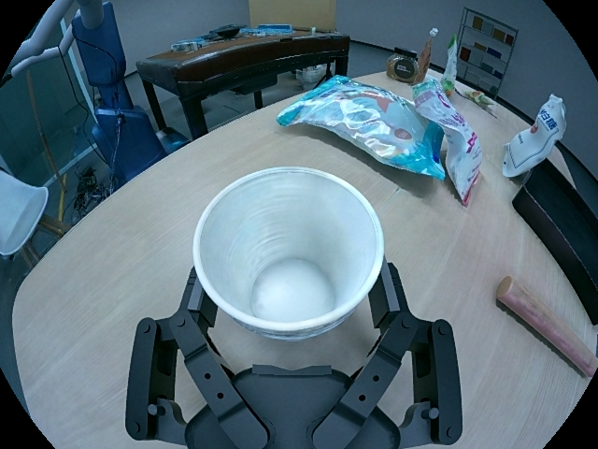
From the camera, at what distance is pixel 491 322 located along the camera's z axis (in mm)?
144

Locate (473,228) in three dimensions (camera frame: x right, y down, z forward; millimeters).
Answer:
(198, 5, 207)

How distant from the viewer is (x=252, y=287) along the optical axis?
0.489ft

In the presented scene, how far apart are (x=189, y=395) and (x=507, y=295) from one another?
277 mm

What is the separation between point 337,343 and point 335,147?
0.765 feet

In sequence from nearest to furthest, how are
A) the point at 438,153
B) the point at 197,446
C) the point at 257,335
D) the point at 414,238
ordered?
the point at 197,446
the point at 257,335
the point at 414,238
the point at 438,153

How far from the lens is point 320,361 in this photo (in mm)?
140

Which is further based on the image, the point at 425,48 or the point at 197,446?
the point at 425,48

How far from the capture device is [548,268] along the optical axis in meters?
0.167

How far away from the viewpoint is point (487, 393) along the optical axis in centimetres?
10.6

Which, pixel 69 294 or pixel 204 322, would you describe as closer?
pixel 204 322

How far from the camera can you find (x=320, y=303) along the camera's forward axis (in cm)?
14.2

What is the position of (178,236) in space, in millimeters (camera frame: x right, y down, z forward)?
(-118, 11, 202)

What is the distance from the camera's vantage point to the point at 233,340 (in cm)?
14.8

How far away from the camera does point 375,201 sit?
228 mm

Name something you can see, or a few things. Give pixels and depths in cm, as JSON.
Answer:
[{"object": "teal snack bag", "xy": [404, 137], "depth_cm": 23.7}, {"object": "white bag", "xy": [529, 155], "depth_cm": 22.1}, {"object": "jar", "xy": [397, 66], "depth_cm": 46.1}, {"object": "wooden rolling pin", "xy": [532, 303], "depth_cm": 12.4}]

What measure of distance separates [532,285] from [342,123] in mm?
309

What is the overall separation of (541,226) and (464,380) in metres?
0.246
